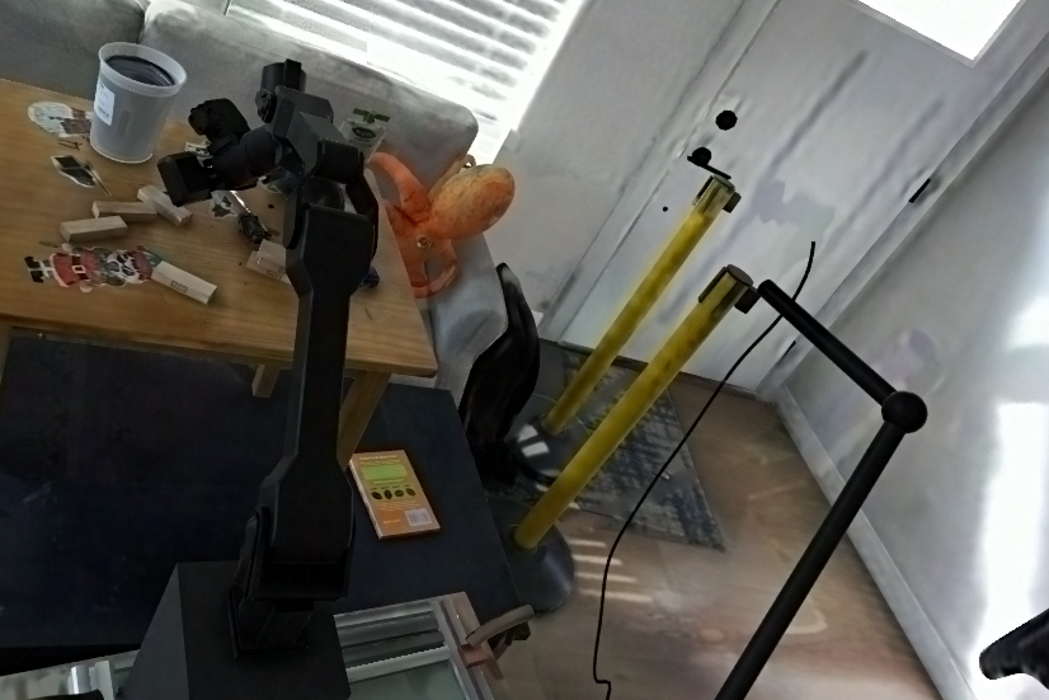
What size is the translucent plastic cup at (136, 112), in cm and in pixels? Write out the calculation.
Actual size ≈ 16.9 cm
Edge pixels: (131, 162), (145, 45)
Apparent size = √((145 - 131)² + (162 - 45)²) = 118 px
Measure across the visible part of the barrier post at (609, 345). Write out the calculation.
Actual size ≈ 100.5 cm
Edge pixels: (522, 469), (728, 180)
Apparent size = √((728 - 522)² + (469 - 180)²) = 355 px
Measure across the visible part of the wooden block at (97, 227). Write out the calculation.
Actual size ≈ 7.8 cm
Edge pixels: (61, 233), (126, 224)
Apparent size = √((126 - 61)² + (233 - 224)²) = 66 px
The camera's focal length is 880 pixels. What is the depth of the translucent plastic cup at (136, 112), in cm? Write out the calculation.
Distance from the camera = focal length × actual size / apparent size = 880 × 16.9 / 118 = 126.0 cm
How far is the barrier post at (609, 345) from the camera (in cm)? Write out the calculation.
Distance from the camera = focal length × actual size / apparent size = 880 × 100.5 / 355 = 249.1 cm
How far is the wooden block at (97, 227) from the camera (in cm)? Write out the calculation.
Distance from the camera = focal length × actual size / apparent size = 880 × 7.8 / 66 = 104.0 cm
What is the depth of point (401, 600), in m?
1.530
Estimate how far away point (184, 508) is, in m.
1.483
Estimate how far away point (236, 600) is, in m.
0.783
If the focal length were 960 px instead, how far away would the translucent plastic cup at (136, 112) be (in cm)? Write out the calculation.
Distance from the camera = focal length × actual size / apparent size = 960 × 16.9 / 118 = 137.5 cm
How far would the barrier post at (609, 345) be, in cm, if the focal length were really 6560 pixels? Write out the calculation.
Distance from the camera = focal length × actual size / apparent size = 6560 × 100.5 / 355 = 1857.1 cm
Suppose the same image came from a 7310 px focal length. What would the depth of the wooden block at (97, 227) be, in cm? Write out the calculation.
Distance from the camera = focal length × actual size / apparent size = 7310 × 7.8 / 66 = 863.9 cm
